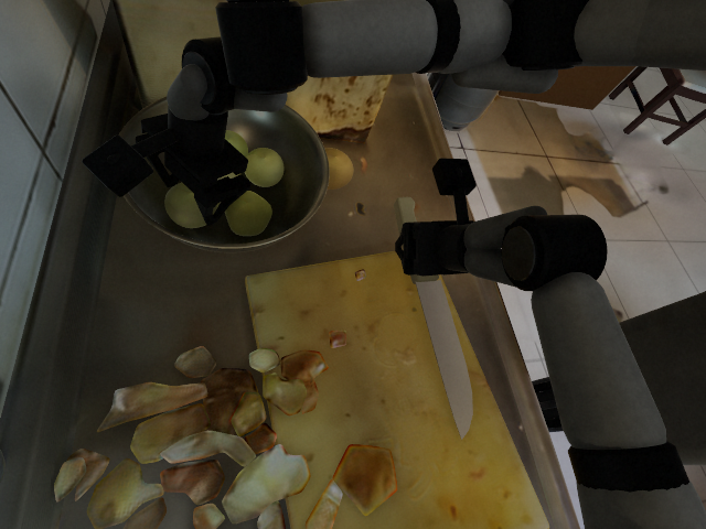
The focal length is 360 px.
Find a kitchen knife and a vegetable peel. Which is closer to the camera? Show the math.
Kitchen knife: at (449, 336), depth ≈ 49.5 cm
Vegetable peel: at (259, 485), depth ≈ 35.8 cm
Compare the depths: 35.8 < 49.5
Answer: vegetable peel
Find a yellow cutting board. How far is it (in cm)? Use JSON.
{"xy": [367, 389], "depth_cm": 44.4}
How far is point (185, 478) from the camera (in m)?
0.36
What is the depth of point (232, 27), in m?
0.26
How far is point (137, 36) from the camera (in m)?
0.47
